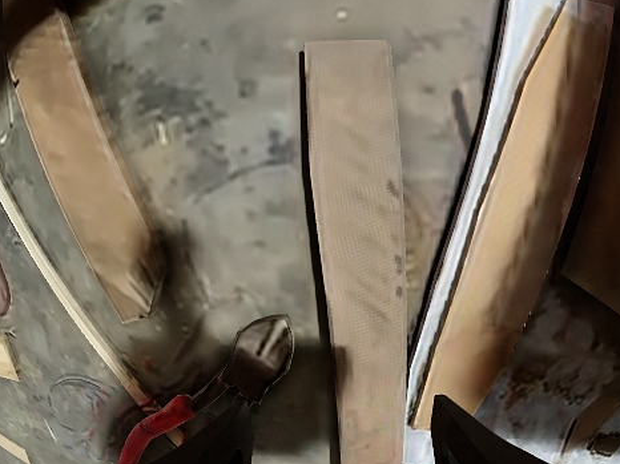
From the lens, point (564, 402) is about 0.169 metres away.
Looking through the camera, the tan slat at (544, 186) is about 0.146 metres away.
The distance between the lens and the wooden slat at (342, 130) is 0.156 metres.
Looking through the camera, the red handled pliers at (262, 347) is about 0.183 metres away.
